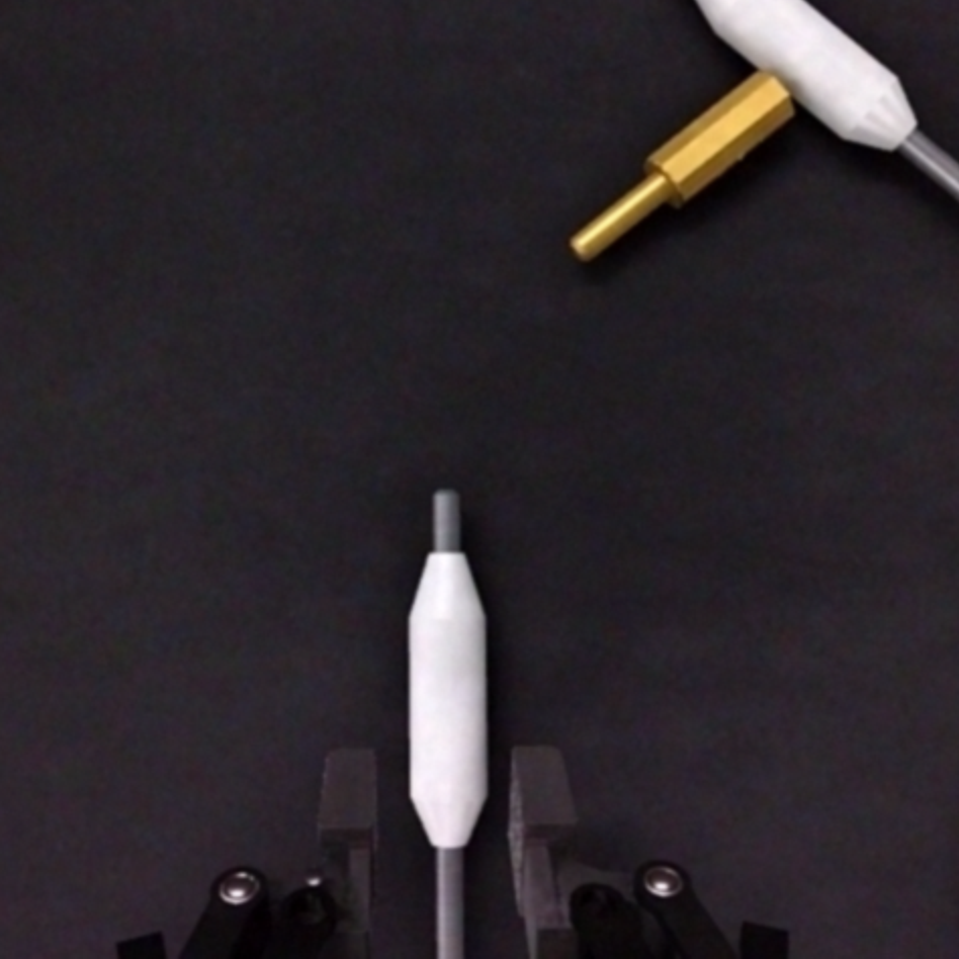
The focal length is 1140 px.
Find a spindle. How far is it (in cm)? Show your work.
Position in the image: (458, 759)
Endpoints: (411, 724), (485, 724)
Span in pixels = 485 - 411 = 74 px
Actual span ≈ 1.2 cm
Distance = focal length * actual span / span in pixels = 1140 * 1.2 / 74 = 18.5 cm
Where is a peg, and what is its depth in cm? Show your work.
Position in the image: (696, 170)
Endpoints: (574, 253), (783, 87)
Span in pixels = sqrt((783 - 574)^2 + (253 - 87)^2) = 267 px
Actual span ≈ 4.7 cm
Distance = focal length * actual span / span in pixels = 1140 * 4.7 / 267 = 20.1 cm
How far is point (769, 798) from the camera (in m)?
0.203
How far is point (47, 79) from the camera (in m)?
0.210
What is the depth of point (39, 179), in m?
0.209
